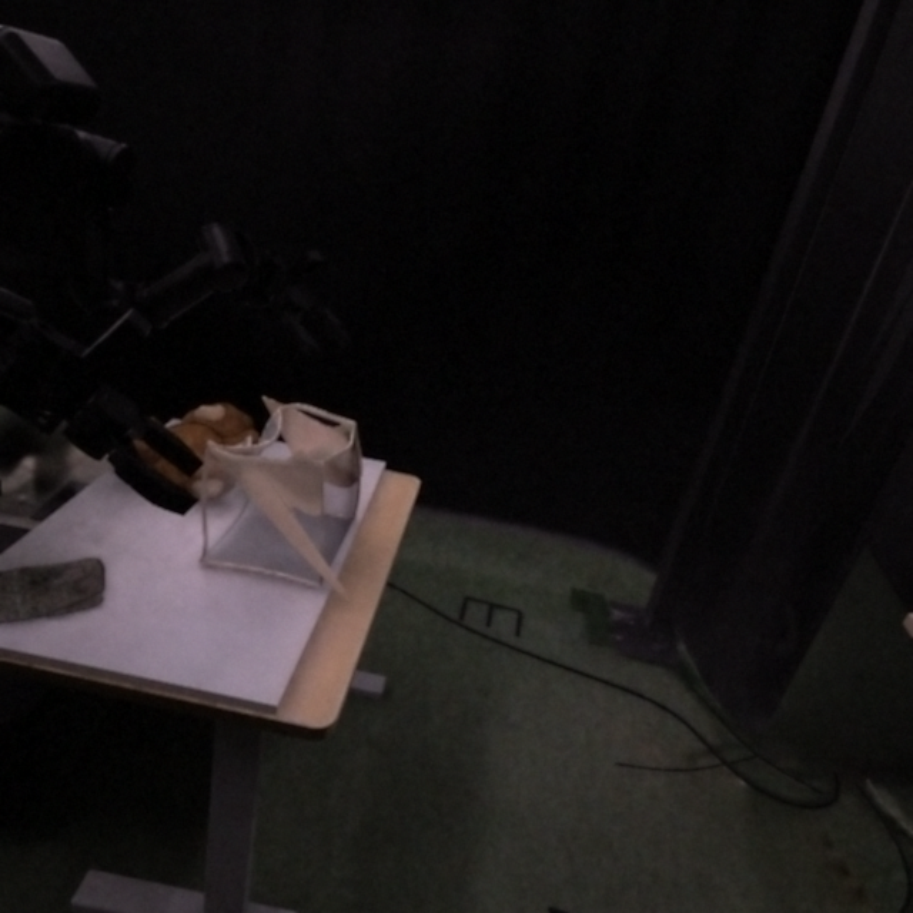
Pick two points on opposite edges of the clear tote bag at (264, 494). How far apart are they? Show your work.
Physical size ≈ 28.7 cm
Endpoints: (202, 489), (357, 503)
Size in the image = sqrt((357 - 202)^2 + (503 - 489)^2) = 156 px
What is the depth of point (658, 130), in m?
1.898
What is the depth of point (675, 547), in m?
2.238
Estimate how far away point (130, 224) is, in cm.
219.9
